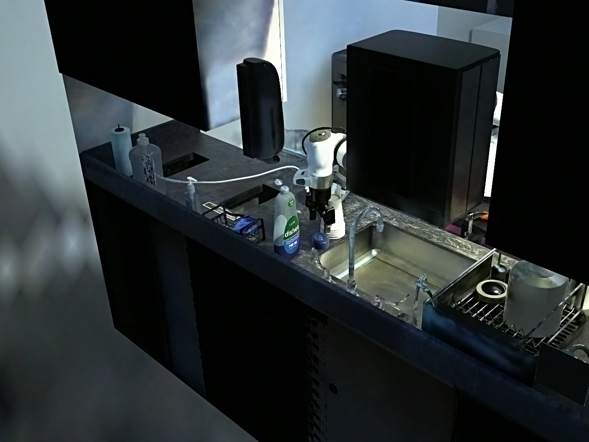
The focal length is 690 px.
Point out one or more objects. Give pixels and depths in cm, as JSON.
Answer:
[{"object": "dish soap bottle", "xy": [284, 236], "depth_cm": 225.0}, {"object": "black wire holder", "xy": [263, 229], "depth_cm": 242.1}]

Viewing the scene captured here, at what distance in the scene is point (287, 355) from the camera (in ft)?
7.607

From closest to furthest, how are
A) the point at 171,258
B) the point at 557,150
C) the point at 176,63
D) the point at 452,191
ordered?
the point at 557,150 < the point at 452,191 < the point at 176,63 < the point at 171,258

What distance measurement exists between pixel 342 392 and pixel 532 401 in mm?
712

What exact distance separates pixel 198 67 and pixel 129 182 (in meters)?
0.775

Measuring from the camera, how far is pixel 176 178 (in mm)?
2892

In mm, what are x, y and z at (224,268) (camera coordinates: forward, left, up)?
(2402, 244, -166)

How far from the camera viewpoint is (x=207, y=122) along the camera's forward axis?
84.25 inches

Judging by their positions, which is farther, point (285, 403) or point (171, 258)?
point (171, 258)

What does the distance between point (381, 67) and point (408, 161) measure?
22.4cm

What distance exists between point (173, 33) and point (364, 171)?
0.760 metres

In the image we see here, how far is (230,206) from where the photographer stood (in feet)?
8.986

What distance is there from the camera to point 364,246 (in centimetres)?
255.5

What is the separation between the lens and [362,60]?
1.630 meters

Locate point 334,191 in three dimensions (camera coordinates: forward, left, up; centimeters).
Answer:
(263.9, -15.2, 11.3)

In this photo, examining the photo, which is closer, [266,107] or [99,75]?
[266,107]

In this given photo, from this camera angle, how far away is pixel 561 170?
1.314 m

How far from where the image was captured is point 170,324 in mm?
2920
